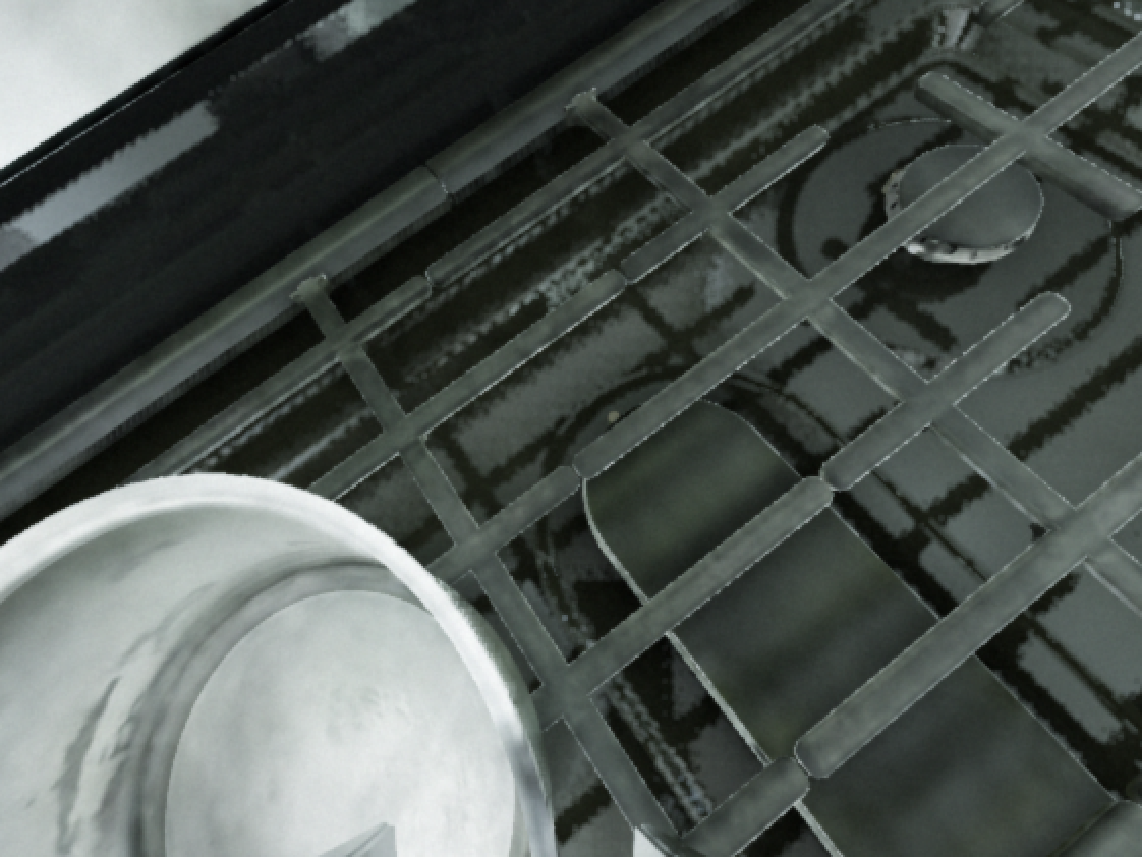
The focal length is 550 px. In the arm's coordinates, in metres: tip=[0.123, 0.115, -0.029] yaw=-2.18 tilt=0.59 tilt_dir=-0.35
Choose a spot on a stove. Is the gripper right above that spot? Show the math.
Stove: pixel (758, 803)
Going straight down, the gripper lands at: (542, 779)
Gap right in the image: about 0.054 m
Gap up in the image: about -0.011 m
Image right, in the arm's axes = (cos(yaw), sin(yaw)) = (cos(-2.18), sin(-2.18)) = (-0.572, -0.820)
Image up, in the arm's axes = (-sin(yaw), cos(yaw)) = (0.820, -0.572)
Move = gap right * image right + gap up * image up = 0.054 * (-0.572, -0.820) + (-0.011) * (0.820, -0.572) = (-0.040, -0.038) m
Target = tip + move = (0.123, 0.115) + (-0.040, -0.038) = (0.083, 0.077) m
Distance to move = sqrt((-0.040)^2 + (-0.038)^2) = 0.055 m
Lined up (within 0.02 m)? 0.055 >= 0.02, so no
